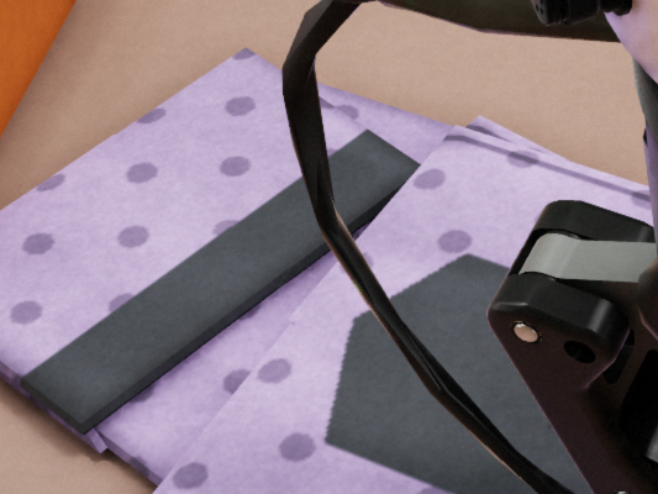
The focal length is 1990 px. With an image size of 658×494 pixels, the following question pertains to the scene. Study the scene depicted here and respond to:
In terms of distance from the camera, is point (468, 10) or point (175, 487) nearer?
point (468, 10)

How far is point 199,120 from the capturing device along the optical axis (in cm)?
55.4

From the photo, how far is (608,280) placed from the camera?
1.106ft

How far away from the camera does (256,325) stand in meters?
0.499

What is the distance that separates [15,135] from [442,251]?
0.144 meters

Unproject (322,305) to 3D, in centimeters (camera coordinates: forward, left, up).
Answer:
(48.9, 0.2, -1.4)

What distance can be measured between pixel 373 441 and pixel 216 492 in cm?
3.8

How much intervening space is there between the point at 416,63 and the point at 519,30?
0.918ft

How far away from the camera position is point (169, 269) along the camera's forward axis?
511 mm

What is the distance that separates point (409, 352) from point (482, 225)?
16.8 centimetres

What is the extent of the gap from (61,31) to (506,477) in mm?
235

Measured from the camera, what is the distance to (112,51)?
59.7 cm

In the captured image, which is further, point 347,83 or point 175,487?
point 347,83

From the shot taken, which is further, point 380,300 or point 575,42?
point 575,42

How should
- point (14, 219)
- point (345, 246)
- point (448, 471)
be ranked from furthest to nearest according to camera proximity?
1. point (14, 219)
2. point (448, 471)
3. point (345, 246)

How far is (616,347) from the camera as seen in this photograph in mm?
339

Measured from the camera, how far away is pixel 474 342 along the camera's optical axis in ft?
1.556

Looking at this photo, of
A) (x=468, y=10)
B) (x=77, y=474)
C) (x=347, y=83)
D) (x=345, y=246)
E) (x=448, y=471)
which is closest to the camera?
(x=468, y=10)

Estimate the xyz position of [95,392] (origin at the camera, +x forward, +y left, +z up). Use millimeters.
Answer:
(483, 57, -35)

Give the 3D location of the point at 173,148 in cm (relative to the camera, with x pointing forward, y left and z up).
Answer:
(54.7, 4.3, 2.7)

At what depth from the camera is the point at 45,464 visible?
48.1 centimetres

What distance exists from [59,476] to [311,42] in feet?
0.623

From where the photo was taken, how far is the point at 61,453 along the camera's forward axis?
0.483 meters
